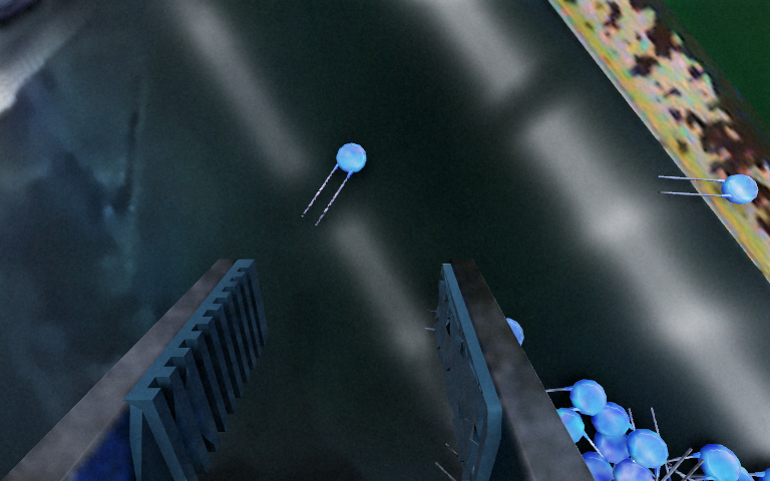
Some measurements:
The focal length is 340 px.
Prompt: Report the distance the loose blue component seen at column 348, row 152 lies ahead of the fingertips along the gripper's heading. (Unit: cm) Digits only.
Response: 7.2

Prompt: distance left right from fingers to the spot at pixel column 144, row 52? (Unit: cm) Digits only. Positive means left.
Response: 10.1

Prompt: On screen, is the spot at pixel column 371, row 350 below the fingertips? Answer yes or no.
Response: Yes.

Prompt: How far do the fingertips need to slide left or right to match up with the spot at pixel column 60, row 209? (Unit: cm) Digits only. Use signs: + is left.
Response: 12.9

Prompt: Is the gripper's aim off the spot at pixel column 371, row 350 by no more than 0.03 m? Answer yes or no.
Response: No.

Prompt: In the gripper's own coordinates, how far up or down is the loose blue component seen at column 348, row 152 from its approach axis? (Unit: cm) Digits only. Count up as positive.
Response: 2.4

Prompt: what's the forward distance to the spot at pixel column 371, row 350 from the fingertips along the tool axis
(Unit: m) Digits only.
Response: 0.031

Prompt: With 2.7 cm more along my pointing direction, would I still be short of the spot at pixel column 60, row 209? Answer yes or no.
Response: Yes.

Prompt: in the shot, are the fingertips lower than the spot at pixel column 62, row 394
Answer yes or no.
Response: No.

